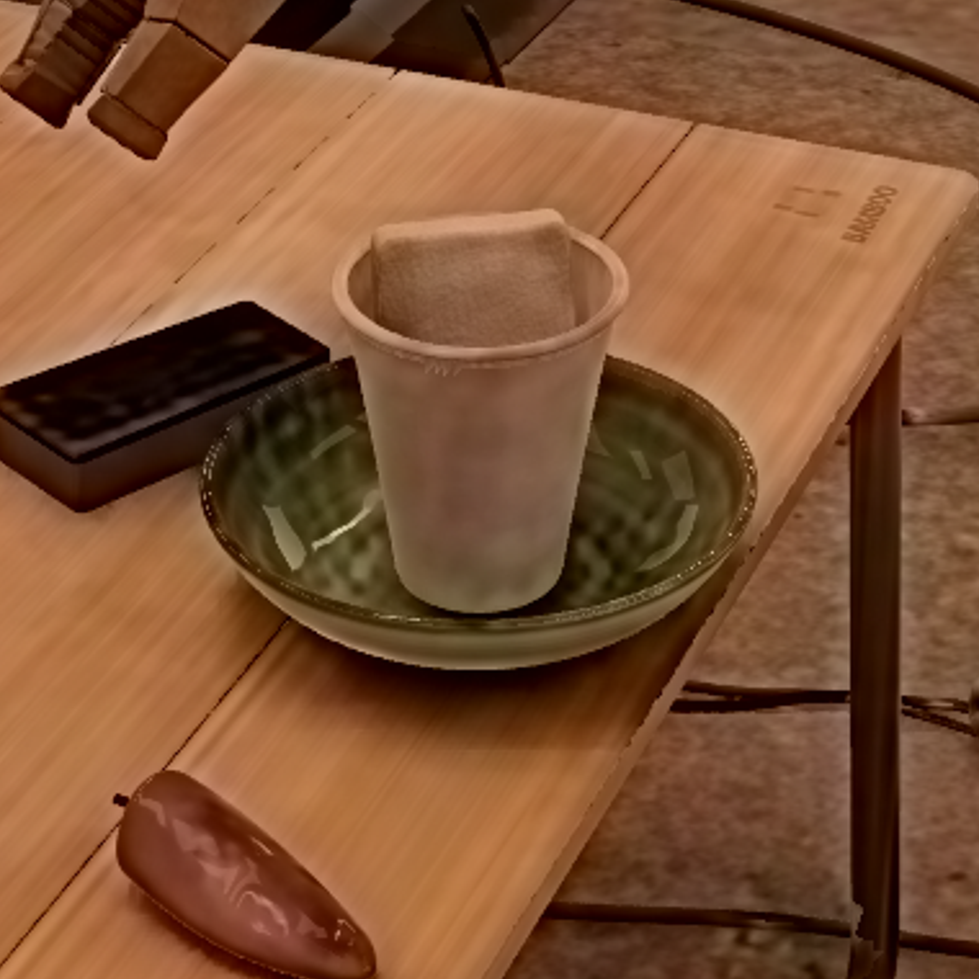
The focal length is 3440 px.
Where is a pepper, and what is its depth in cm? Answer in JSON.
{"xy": [307, 928], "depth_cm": 107.5}
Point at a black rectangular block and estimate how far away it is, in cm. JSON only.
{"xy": [45, 423], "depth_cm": 133.8}
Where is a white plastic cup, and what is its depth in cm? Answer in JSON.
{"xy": [495, 431], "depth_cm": 120.9}
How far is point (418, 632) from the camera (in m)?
1.178
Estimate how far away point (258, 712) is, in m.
1.217
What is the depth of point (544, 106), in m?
1.677
